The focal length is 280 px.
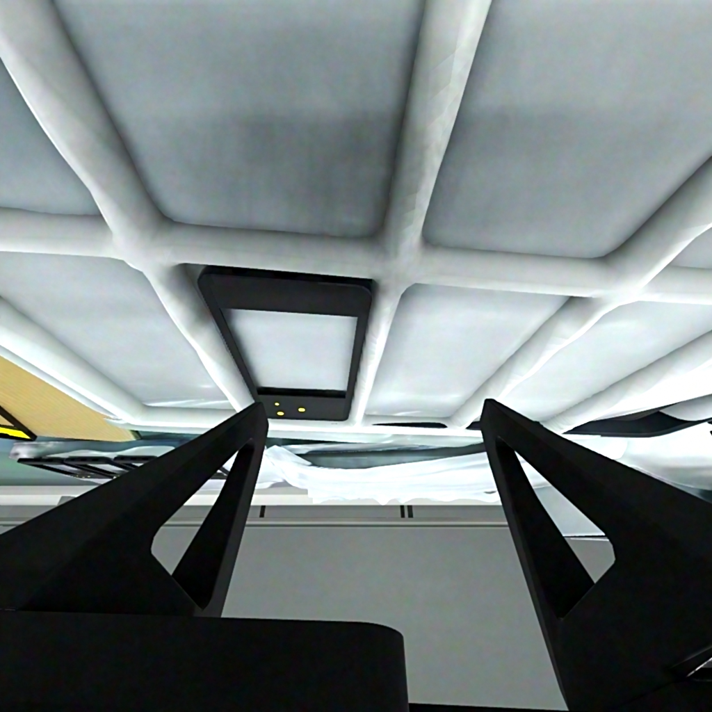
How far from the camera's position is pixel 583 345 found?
0.555ft

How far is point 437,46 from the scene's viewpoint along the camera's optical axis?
0.061m

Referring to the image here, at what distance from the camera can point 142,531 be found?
0.058 meters

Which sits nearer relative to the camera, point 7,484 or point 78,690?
point 78,690

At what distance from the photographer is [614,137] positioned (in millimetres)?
82

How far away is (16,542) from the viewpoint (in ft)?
0.155

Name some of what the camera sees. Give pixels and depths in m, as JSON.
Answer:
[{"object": "white sheet", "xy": [315, 492], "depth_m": 0.663}, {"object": "white compartment tray", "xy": [52, 94], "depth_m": 0.067}]

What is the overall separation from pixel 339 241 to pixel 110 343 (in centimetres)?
15.6

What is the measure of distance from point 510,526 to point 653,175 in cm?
12.2

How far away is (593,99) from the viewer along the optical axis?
0.075m

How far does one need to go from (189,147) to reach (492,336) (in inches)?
6.21

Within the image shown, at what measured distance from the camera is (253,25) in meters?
0.065

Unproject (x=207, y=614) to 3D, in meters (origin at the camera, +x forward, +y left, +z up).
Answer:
(0.079, 0.042, -0.072)

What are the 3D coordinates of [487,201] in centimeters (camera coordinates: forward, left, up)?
(9.8, -4.5, 5.3)

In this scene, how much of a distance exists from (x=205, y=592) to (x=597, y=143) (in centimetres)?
17.4

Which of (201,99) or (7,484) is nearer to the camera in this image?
(201,99)

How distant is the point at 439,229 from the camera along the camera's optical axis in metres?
0.107

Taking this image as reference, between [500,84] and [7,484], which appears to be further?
[7,484]
